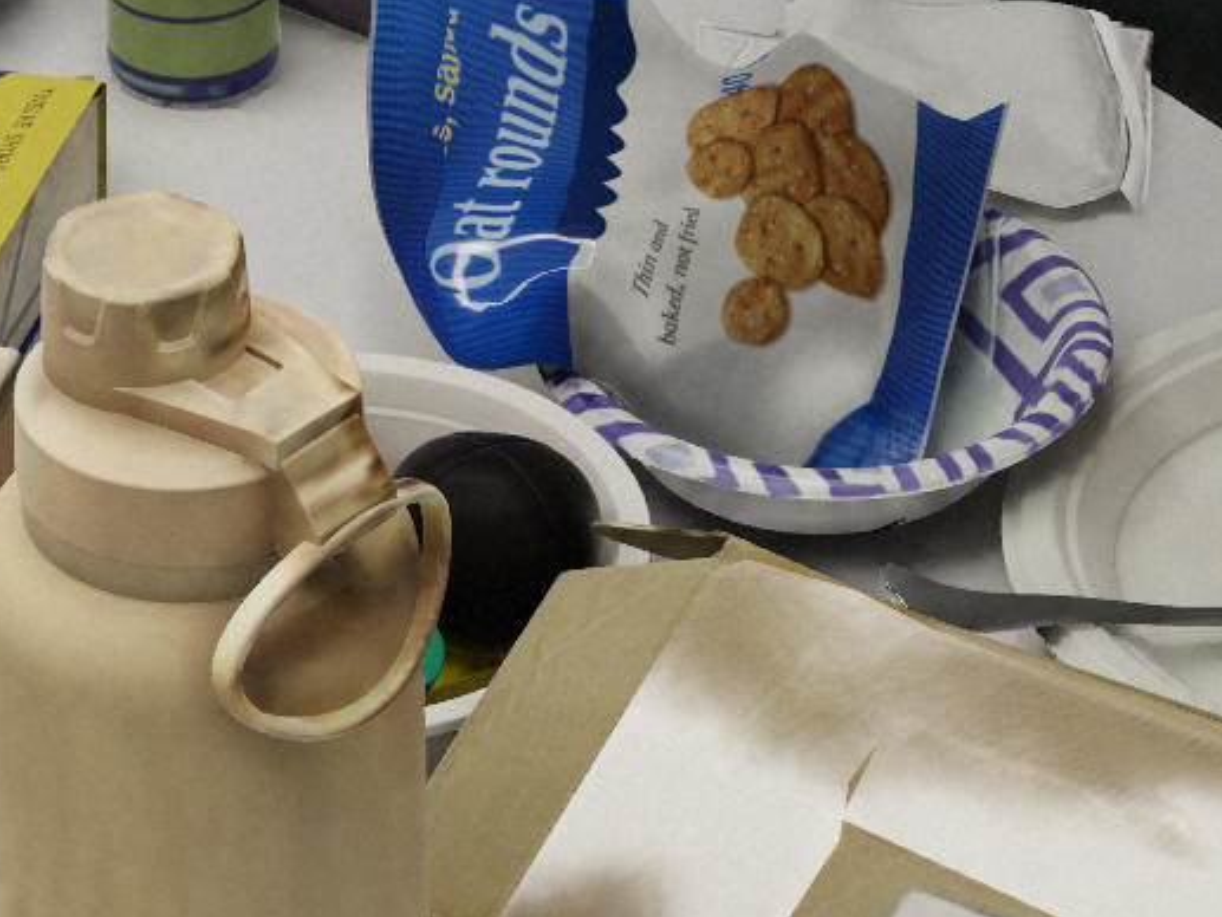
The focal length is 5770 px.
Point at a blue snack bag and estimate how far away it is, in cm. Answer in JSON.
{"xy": [743, 194], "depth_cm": 149.8}
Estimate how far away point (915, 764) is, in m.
1.295
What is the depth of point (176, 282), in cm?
112.1
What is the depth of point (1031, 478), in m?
1.485
